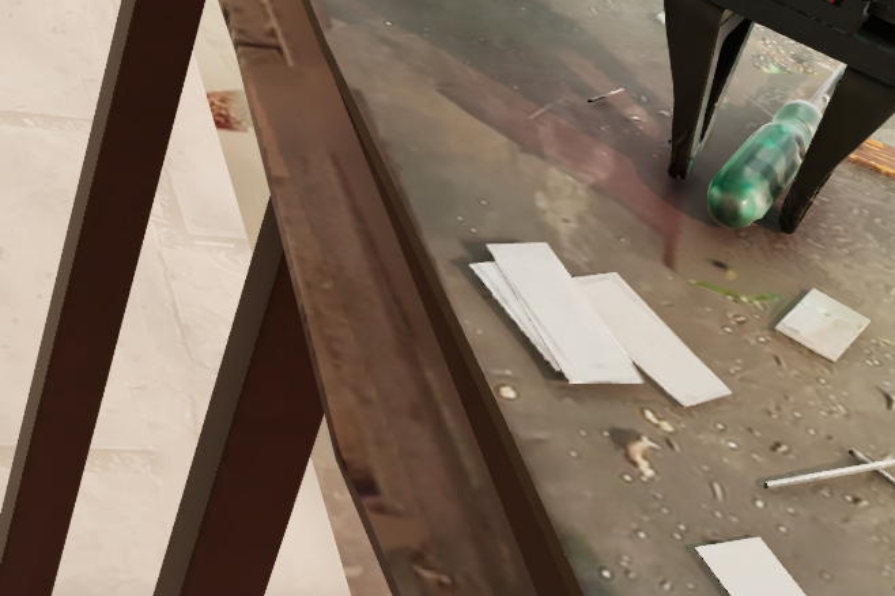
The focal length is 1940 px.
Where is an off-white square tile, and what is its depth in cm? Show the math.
Location: (838, 323)
Endpoints: (793, 308), (852, 342)
Size in pixels = √((852 - 793)² + (342 - 308)²) = 68 px
Physical size ≈ 2.0 cm
Depth = focal length · physical size / size in pixels = 1940 · 2.0 / 68 = 57.1 cm
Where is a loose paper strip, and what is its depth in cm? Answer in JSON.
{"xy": [561, 334], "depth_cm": 53.1}
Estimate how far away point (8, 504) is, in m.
1.19
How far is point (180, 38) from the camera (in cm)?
102.0
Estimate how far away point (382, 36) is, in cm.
66.2
